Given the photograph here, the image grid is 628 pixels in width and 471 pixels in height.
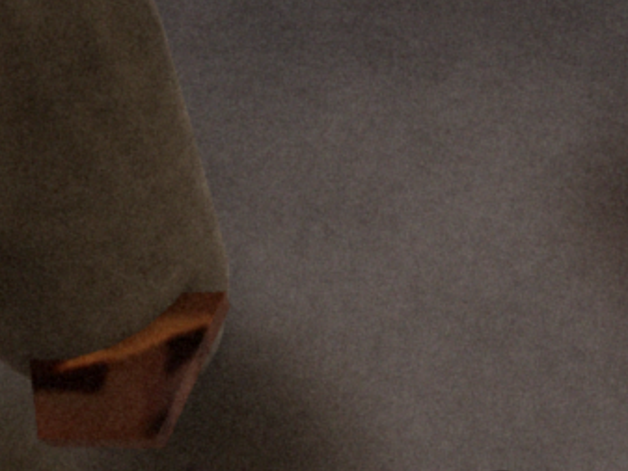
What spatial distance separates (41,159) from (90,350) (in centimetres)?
21.4

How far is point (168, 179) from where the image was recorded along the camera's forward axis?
1.404 feet

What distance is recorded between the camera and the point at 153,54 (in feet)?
1.245

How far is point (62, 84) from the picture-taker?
1.036ft

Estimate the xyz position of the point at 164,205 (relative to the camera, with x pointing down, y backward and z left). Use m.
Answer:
(-0.020, -0.435, 0.101)

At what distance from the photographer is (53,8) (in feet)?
0.987

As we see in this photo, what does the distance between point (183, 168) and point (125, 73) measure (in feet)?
0.357

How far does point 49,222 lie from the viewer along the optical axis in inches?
13.88

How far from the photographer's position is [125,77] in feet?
1.156

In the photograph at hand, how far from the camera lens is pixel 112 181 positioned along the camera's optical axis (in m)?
0.368

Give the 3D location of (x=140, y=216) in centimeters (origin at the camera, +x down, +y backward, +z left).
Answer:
(-1.2, -41.2, 11.2)

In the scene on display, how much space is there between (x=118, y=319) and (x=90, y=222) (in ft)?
0.394

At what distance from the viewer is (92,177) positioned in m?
0.354

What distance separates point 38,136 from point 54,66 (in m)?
0.036

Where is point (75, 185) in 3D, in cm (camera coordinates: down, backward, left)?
(-2.7, -34.8, 13.1)

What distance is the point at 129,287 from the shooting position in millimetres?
451
